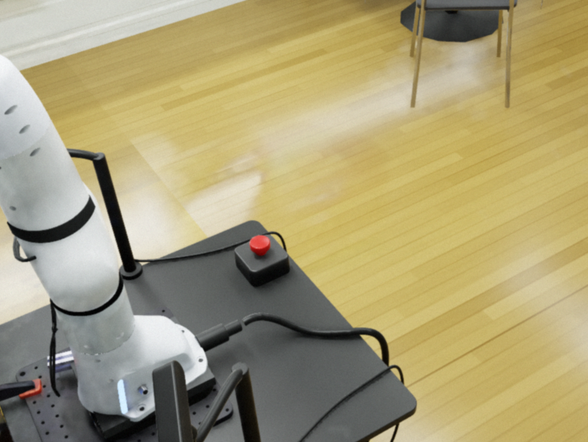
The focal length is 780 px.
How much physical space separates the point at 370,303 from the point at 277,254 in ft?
3.623

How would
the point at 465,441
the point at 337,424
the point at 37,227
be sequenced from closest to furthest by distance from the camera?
the point at 37,227 → the point at 337,424 → the point at 465,441

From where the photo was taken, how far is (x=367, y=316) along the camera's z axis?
258.3cm

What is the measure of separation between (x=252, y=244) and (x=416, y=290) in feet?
3.985

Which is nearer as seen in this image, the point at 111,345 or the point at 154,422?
the point at 111,345

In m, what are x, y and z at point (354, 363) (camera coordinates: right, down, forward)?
(0.109, 0.259, 1.412)

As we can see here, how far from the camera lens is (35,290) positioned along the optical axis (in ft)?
9.132

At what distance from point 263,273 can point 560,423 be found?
115.8 cm

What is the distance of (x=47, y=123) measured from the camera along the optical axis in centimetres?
99.7

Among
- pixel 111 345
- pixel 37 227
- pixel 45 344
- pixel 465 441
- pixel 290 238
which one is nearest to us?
pixel 37 227

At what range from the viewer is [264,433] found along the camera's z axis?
1310mm

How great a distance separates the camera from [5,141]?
95.3 centimetres

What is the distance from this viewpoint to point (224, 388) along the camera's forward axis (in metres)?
1.041

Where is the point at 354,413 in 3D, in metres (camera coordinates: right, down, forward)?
(0.103, 0.329, 1.329)

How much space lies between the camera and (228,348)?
1460 mm

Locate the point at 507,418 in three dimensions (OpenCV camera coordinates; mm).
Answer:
(620, 575, 2240)

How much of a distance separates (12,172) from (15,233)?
0.100m

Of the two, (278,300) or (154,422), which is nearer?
(154,422)

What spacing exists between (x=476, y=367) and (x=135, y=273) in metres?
1.227

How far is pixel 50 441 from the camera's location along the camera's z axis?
51.76 inches

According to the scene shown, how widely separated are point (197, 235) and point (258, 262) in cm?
141.6

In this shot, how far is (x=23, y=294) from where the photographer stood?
2772mm

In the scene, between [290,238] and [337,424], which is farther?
[290,238]
